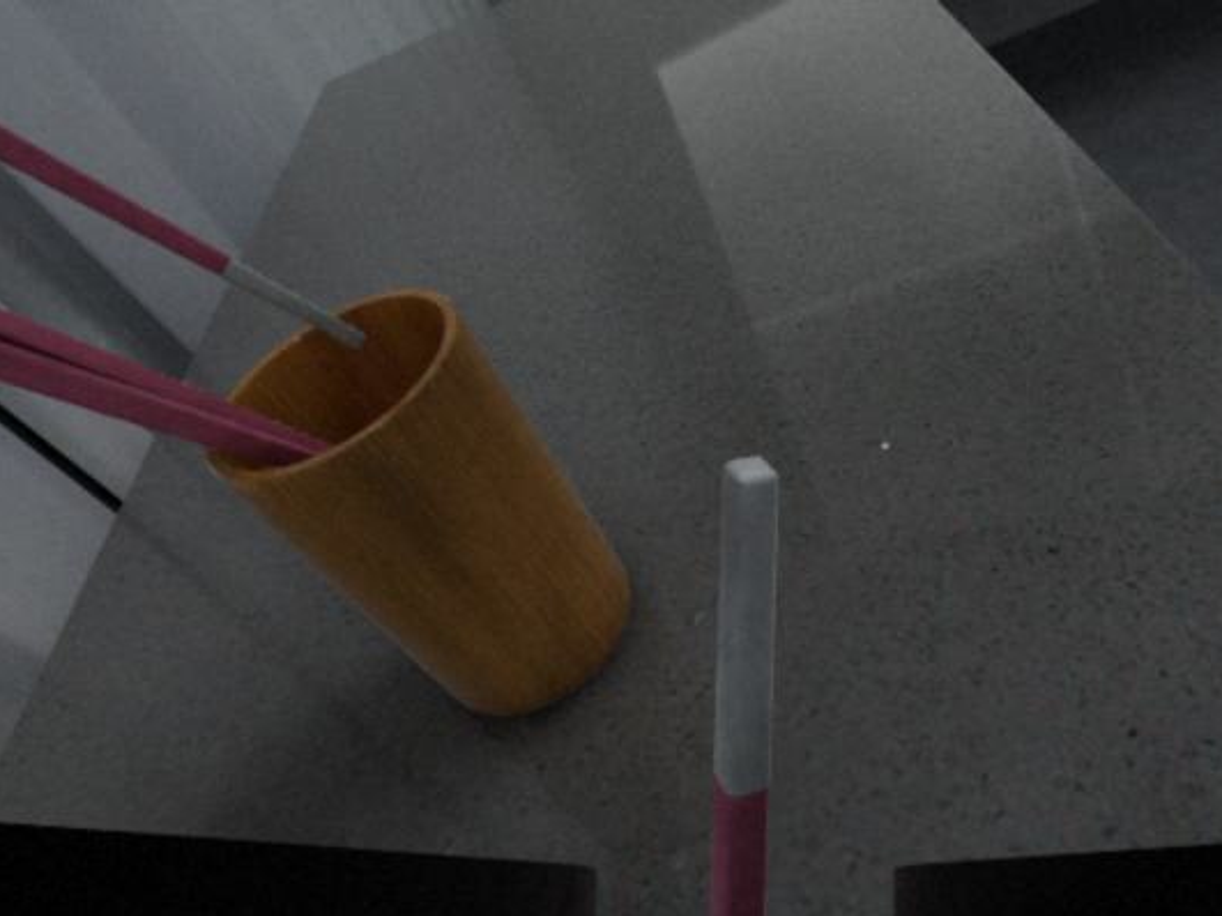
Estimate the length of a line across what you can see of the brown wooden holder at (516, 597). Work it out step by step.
Real size ≈ 14.8 cm
Opposite edges: (286, 341), (605, 659)
Size in the image = √((605 - 286)² + (659 - 341)²) = 450 px
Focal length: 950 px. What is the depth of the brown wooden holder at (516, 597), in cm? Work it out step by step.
Depth = focal length × real size / size in the image = 950 × 14.8 / 450 = 31.2 cm
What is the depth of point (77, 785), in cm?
39.5
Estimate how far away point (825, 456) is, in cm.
37.5
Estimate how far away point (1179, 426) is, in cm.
32.5
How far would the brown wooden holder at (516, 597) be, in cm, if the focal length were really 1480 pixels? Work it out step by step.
Depth = focal length × real size / size in the image = 1480 × 14.8 / 450 = 48.7 cm
